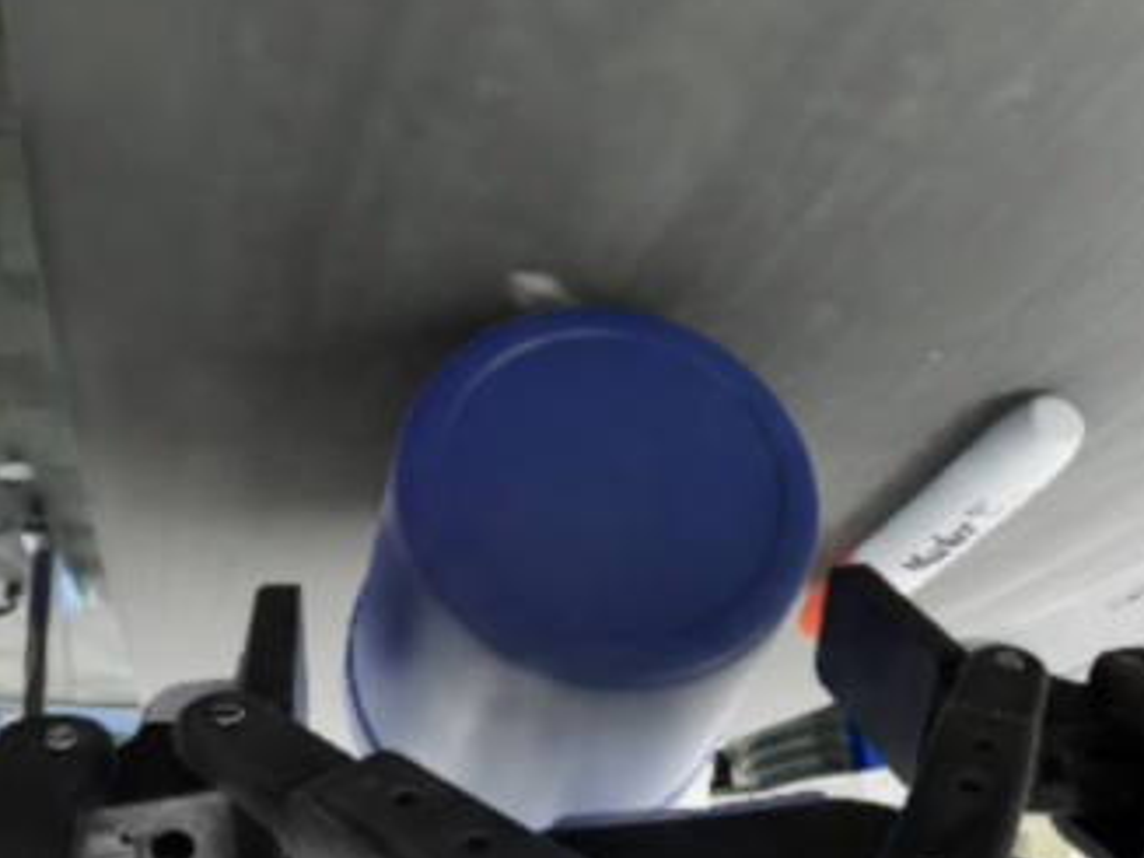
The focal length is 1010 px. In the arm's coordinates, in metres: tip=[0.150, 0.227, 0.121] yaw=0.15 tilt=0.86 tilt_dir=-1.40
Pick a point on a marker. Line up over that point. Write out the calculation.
Marker: at (921, 551)
Spot straight below the gripper: (548, 457)
Gap right in the picture ≈ 0.097 m
Gap up in the picture ≈ -0.040 m
Picture right, in the arm's axes = (cos(yaw), sin(yaw)) = (cos(0.15), sin(0.15)) = (0.989, 0.149)
Picture up, in the arm's axes = (-sin(yaw), cos(yaw)) = (-0.149, 0.989)
Move = gap right × picture right + gap up × picture up = 0.097 × (0.989, 0.149) + (-0.040) × (-0.149, 0.989) = (0.102, -0.025) m
New position = tip + move = (0.150, 0.227) + (0.102, -0.025) = (0.252, 0.202) m
Distance to move = √(0.102² + (-0.025)²) = 0.105 m
Already lined up (within 0.02 m)? 0.105 ≥ 0.02, so no
